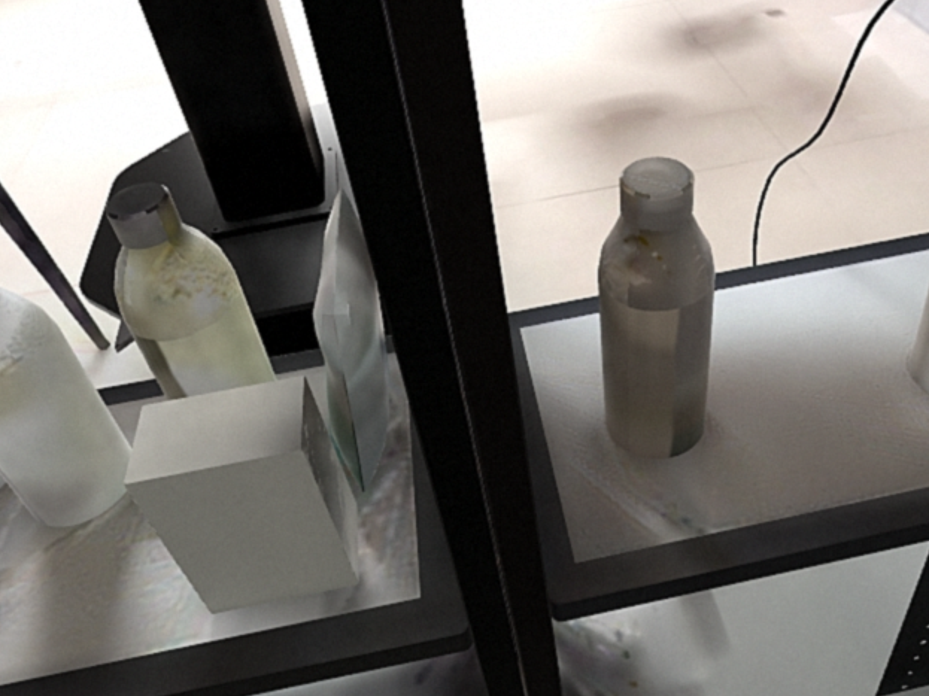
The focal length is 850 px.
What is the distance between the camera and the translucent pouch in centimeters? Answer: Approximately 61.5 cm
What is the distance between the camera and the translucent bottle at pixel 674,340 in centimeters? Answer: Approximately 58.7 cm
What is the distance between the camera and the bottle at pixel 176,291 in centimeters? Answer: Approximately 57.7 cm
